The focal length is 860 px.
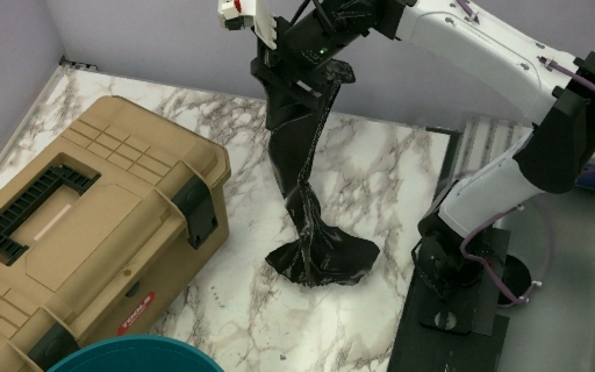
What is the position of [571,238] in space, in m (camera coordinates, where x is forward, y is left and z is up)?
(1.260, -0.399, -0.077)

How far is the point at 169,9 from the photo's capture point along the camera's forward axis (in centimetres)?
144.4

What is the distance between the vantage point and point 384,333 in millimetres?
1191

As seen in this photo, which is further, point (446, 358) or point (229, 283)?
point (229, 283)

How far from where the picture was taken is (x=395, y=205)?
52.16 inches

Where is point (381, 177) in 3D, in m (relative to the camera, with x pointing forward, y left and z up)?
(1.361, -0.133, 0.014)

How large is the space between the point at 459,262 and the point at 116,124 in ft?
1.635

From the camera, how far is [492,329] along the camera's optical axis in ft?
3.862

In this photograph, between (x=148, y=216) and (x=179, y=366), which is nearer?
(x=179, y=366)

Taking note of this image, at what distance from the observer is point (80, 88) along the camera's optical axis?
1.539m

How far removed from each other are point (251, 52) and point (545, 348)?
2.225 feet

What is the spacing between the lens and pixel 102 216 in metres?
1.079

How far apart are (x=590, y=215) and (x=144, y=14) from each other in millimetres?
796

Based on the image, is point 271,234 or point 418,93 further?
point 418,93

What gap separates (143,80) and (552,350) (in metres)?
0.845

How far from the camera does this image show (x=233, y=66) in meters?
1.507

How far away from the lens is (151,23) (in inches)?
58.41

